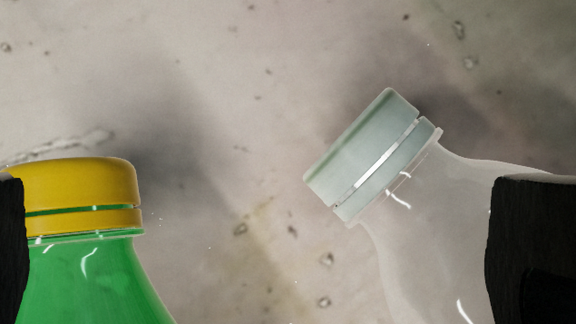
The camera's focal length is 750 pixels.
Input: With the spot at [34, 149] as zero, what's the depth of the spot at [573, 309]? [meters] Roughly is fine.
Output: Roughly -0.11 meters.
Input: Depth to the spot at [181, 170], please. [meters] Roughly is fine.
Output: Roughly 0.19 meters.
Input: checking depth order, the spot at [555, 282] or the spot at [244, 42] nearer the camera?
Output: The spot at [555, 282].
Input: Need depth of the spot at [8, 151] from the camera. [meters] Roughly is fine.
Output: Roughly 0.19 meters.
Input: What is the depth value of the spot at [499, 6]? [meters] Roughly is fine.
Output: Roughly 0.20 meters.
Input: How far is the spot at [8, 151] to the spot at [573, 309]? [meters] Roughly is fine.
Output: Roughly 0.15 meters.
